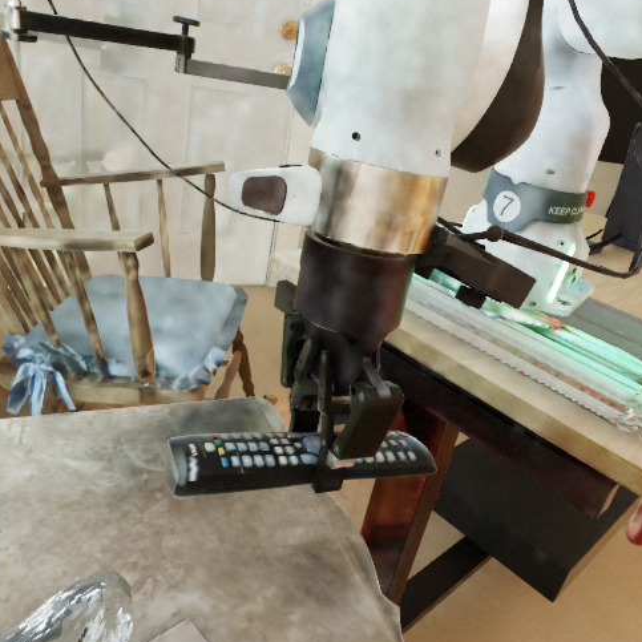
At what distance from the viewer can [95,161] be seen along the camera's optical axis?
6.729ft

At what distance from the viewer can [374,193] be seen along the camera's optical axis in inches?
13.10

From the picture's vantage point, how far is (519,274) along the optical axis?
14.77 inches

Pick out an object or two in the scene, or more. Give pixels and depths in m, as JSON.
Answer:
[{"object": "black tv remote", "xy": [245, 468], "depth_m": 0.394}]

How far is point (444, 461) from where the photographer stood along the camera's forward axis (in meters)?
0.790

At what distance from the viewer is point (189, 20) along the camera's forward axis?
0.848m

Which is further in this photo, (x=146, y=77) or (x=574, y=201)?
(x=146, y=77)

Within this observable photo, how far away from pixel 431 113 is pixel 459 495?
1.063m

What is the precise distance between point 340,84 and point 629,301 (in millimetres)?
860

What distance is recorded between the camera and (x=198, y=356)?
1142mm

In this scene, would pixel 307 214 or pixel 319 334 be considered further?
pixel 319 334

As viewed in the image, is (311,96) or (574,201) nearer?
(311,96)

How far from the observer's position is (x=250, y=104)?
7.133 feet

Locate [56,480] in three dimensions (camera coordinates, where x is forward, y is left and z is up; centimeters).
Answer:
(62.0, 27.8, -16.8)

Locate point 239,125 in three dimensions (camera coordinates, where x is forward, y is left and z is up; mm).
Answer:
(2201, 296, 714)

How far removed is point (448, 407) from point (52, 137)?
176.4cm

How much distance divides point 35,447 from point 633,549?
1458mm

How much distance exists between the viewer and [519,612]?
1.246 metres
